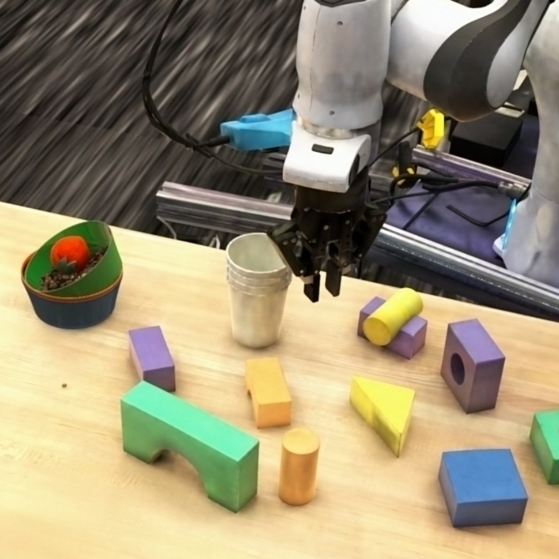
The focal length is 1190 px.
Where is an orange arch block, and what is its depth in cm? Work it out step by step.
Position in the image: (266, 376)
Endpoints: (252, 397), (287, 387)
Span in the image = √((287 - 252)² + (397 - 387)²) = 36 px
Real span ≈ 4.1 cm
Depth = focal length × real span / span in the image = 1190 × 4.1 / 36 = 135.5 cm
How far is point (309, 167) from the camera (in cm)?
111.9
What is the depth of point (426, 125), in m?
1.966
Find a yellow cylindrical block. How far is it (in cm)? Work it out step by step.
Position in the image: (376, 328)
Endpoints: (368, 339), (418, 294)
Span in the image = √((418 - 368)² + (339 - 294)²) = 67 px
Real span ≈ 8.4 cm
Depth = focal length × real span / span in the image = 1190 × 8.4 / 67 = 149.2 cm
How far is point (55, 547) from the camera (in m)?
1.167
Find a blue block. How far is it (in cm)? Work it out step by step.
Position in the image: (488, 495)
Endpoints: (441, 490), (523, 484)
Span in the image = √((523 - 441)² + (490 - 484)²) = 82 px
Real span ≈ 8.7 cm
Depth = focal length × real span / span in the image = 1190 × 8.7 / 82 = 126.3 cm
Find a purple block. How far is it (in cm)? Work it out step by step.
Position in the image: (473, 345)
Endpoints: (465, 412), (479, 322)
Span in the image = √((479 - 465)² + (412 - 322)²) = 91 px
Real span ≈ 10.6 cm
Depth = focal length × real span / span in the image = 1190 × 10.6 / 91 = 138.6 cm
